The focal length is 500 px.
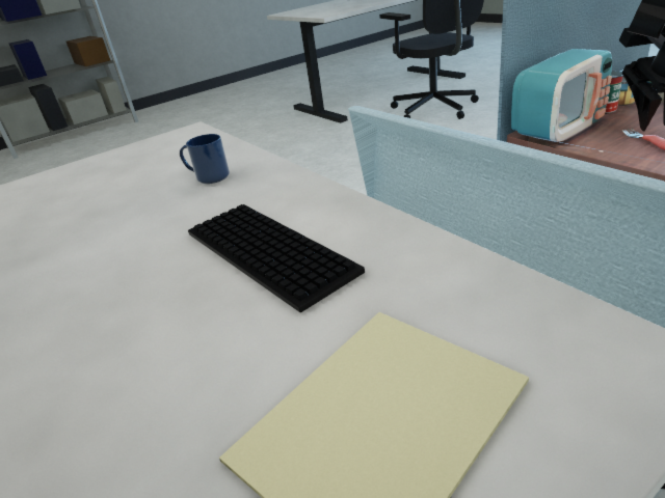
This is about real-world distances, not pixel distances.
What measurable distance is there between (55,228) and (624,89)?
4.390ft

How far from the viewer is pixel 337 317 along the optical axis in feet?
2.29

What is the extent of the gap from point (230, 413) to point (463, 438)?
0.864 feet

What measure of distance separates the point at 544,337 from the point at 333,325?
27.2 centimetres

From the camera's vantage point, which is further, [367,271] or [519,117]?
[519,117]

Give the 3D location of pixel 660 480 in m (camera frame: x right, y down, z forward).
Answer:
(0.298, 0.211, 0.451)

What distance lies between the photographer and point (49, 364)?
2.273 feet

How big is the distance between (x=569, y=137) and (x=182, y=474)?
3.247 feet

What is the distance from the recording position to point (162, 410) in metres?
0.59

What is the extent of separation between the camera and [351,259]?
81.6 cm

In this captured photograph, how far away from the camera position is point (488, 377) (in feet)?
1.85

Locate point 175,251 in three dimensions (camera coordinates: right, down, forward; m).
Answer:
(-0.291, 0.005, 0.916)

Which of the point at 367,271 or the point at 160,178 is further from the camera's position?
the point at 160,178

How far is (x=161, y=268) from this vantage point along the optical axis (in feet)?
2.86

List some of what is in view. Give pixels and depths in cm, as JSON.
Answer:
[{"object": "teal toy microwave", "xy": [570, 76], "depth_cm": 98.5}, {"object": "keyboard", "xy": [283, 258], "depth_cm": 80.9}, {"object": "mug", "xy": [204, 150], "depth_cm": 111.7}]

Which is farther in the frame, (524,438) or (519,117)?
(519,117)

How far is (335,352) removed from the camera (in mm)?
629

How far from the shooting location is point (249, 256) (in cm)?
82.7
